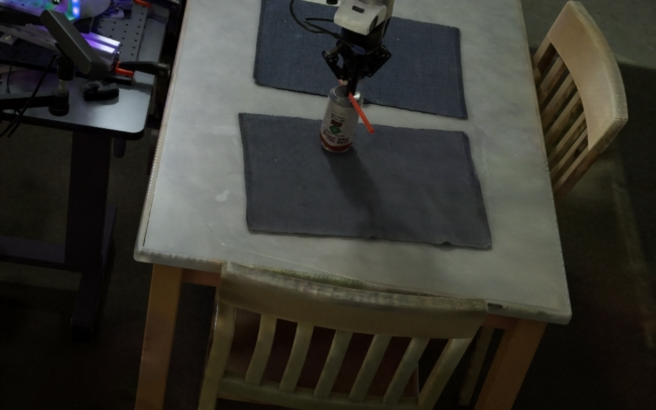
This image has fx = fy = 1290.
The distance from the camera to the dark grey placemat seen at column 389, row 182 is 2.39 m.
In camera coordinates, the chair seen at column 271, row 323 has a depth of 2.05 m.
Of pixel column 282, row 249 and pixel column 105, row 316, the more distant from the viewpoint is pixel column 105, row 316.
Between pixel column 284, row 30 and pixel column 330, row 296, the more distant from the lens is pixel column 284, row 30.
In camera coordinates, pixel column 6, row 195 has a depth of 3.28 m.
